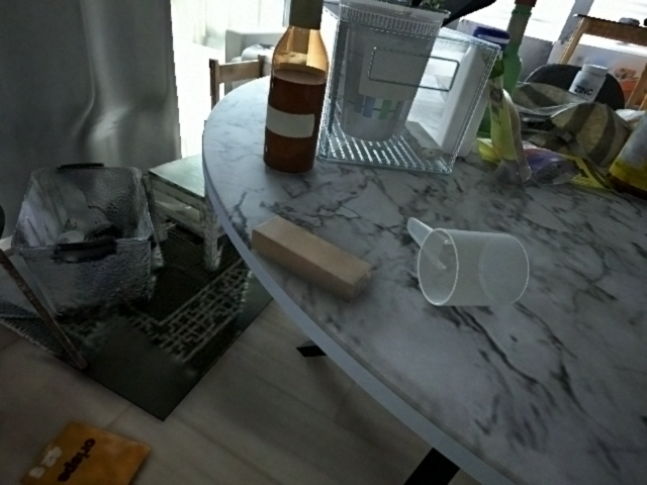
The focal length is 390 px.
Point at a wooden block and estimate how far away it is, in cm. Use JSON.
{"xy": [348, 278], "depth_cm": 22.1}
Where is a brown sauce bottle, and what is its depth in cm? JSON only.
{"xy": [297, 116], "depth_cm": 32.3}
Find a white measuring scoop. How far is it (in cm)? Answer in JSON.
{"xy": [466, 264], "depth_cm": 21.0}
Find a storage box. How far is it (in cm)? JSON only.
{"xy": [103, 262], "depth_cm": 99.2}
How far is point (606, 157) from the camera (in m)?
0.537
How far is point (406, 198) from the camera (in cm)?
35.5
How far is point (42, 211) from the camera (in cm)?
115.1
